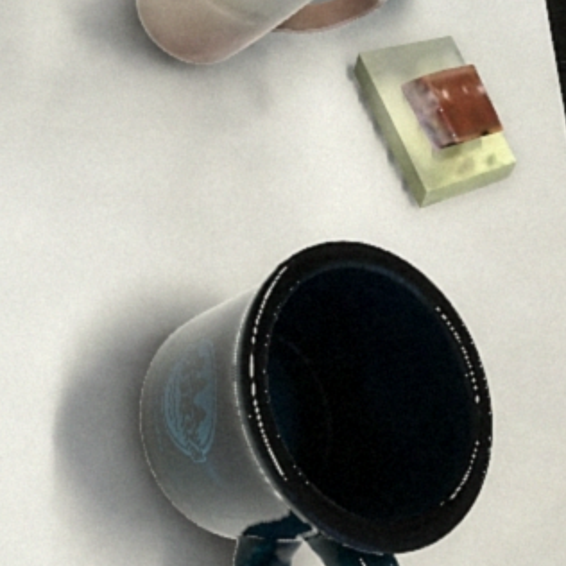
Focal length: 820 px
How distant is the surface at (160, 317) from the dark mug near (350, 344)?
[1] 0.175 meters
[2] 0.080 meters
[2]
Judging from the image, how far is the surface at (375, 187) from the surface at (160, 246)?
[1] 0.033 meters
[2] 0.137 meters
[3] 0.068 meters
[2]
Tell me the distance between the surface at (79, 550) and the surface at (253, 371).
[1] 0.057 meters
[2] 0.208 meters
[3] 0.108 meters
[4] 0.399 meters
[3]
